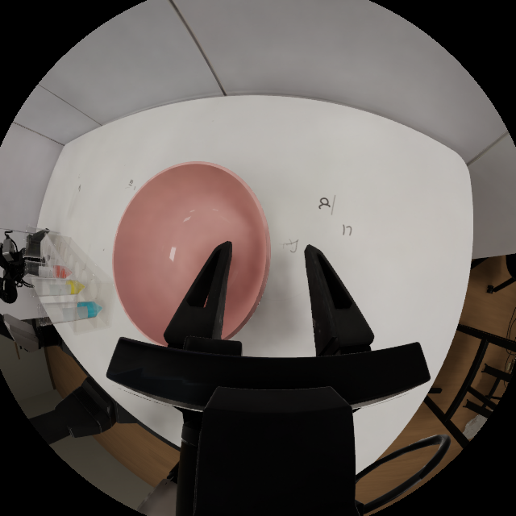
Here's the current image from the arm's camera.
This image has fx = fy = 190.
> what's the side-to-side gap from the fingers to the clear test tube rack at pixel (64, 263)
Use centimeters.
29.5 cm to the left
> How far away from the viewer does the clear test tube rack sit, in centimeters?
approx. 18.3 cm
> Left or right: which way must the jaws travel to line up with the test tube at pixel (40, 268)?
left
